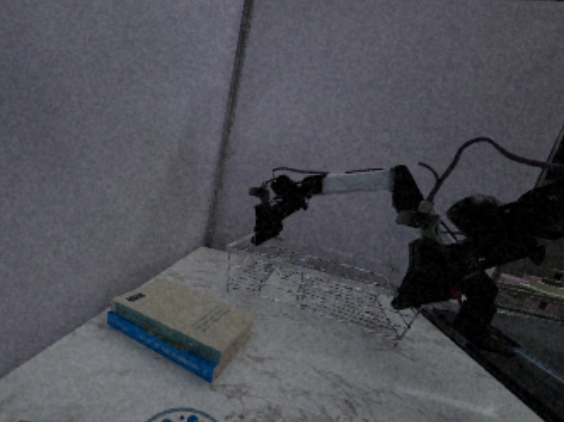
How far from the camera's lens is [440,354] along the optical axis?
570 mm

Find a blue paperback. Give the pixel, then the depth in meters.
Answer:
(200,368), 0.295 meters

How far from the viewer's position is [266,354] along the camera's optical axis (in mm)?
390

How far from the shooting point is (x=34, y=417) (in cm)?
17.3

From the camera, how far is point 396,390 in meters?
0.40

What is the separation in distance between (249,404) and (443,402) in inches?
11.96

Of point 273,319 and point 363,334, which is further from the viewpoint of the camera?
point 363,334

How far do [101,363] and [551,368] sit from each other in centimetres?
87.1

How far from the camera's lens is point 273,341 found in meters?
0.43

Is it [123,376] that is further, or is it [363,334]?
[363,334]

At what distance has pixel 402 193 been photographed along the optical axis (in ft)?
2.50

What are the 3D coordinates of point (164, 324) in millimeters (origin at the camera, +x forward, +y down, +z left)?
(319, 164, 172)

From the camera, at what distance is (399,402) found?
37.7 cm

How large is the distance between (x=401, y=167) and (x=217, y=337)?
632 mm

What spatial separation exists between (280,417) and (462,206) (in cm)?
47.0

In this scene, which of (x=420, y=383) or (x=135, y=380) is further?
(x=420, y=383)

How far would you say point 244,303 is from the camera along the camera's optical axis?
551 mm

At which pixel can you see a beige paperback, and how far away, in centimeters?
(159, 307), 35.8 centimeters

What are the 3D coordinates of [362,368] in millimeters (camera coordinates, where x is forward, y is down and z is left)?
(434, 268, -120)
